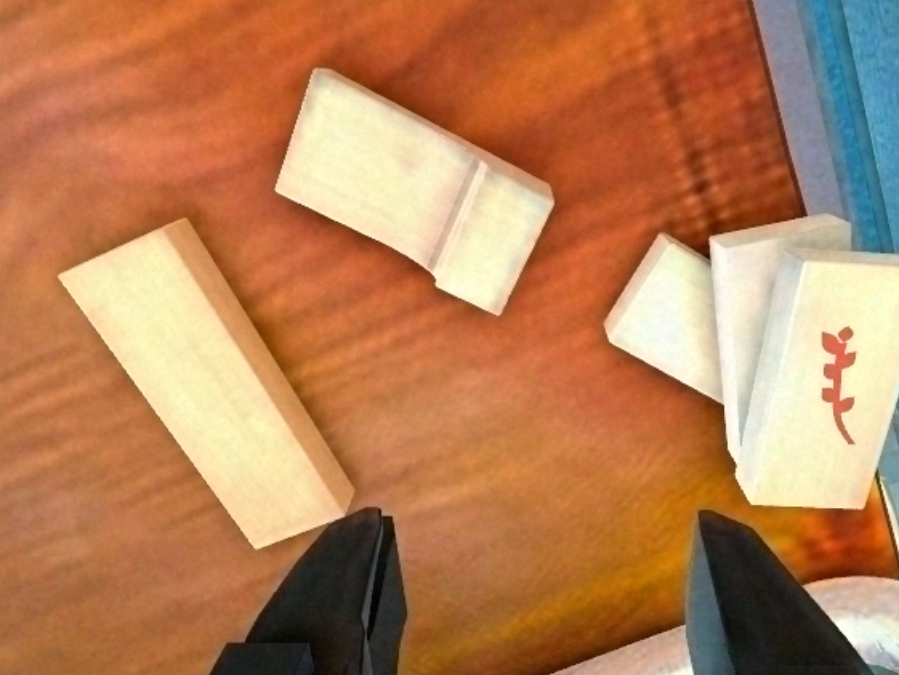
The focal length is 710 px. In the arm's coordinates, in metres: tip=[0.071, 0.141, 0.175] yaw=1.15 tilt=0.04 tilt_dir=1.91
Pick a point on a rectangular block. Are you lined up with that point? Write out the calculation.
Rectangular block: pixel (800, 460)
Where the gripper would land: (537, 390)
Offset right in the image: about 0.063 m
Offset up in the image: about 0.000 m
Image right, in the arm's axes = (cos(yaw), sin(yaw)) = (cos(1.15), sin(1.15)) = (0.408, 0.913)
Image up, in the arm's axes = (-sin(yaw), cos(yaw)) = (-0.913, 0.408)
Move = offset right * image right + offset up * image up = 0.063 * (0.408, 0.913) + 0.000 * (-0.913, 0.408) = (0.026, 0.058) m
Goal = tip + move = (0.071, 0.141) + (0.026, 0.058) = (0.097, 0.199) m
Length of the move = sqrt(0.026^2 + 0.058^2) = 0.064 m
Lined up (within 0.02 m)? 0.064 >= 0.02, so no
